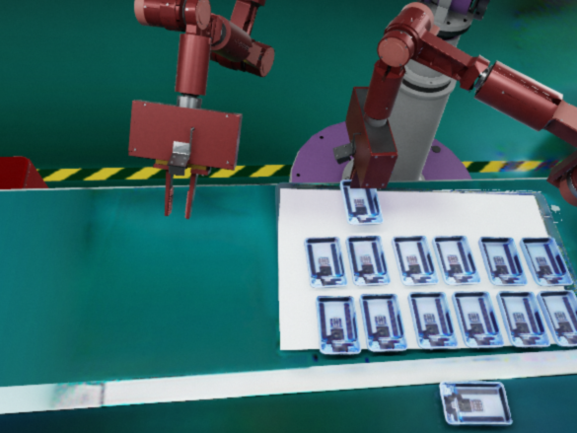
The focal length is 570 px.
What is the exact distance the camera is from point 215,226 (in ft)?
3.37

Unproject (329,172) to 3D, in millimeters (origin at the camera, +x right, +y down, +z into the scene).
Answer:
(124, -133, 1709)

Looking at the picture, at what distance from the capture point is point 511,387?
899mm

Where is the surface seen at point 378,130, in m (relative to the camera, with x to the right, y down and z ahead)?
(0.145, -0.138, 0.923)

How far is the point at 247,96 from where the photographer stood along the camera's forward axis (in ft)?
7.62

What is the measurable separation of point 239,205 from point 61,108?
1.44 meters

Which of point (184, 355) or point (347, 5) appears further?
point (347, 5)

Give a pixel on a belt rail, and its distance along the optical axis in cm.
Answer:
(164,385), 84.5 cm

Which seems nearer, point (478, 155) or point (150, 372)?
point (150, 372)

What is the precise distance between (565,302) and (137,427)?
0.73m

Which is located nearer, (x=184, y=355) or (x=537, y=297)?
(x=184, y=355)

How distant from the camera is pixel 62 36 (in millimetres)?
2451

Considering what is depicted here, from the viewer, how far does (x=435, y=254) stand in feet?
3.35

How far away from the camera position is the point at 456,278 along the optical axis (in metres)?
1.00

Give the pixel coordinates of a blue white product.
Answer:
(361, 256)

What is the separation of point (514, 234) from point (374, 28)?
1.85 metres

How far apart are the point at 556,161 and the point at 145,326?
190.2 centimetres

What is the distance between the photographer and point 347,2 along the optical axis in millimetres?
2789

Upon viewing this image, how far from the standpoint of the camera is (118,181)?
2.00m
